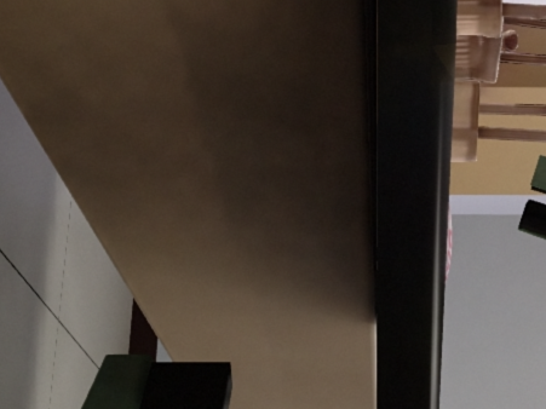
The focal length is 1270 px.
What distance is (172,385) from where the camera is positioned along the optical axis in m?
0.12

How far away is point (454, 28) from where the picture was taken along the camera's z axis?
8.8 cm

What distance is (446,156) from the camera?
0.09m

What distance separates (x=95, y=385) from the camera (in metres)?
0.12

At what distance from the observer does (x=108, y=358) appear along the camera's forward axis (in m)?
0.12

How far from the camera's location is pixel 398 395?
10.3 centimetres

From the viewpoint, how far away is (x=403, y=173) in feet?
0.30

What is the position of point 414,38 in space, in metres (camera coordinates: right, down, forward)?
(0.010, -0.011, 0.087)

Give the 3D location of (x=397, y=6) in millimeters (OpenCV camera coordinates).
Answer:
(9, -14, 86)

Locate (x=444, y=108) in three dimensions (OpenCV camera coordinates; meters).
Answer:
(0.012, -0.007, 0.090)

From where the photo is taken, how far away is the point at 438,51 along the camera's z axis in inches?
3.43

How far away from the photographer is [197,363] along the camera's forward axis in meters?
0.12
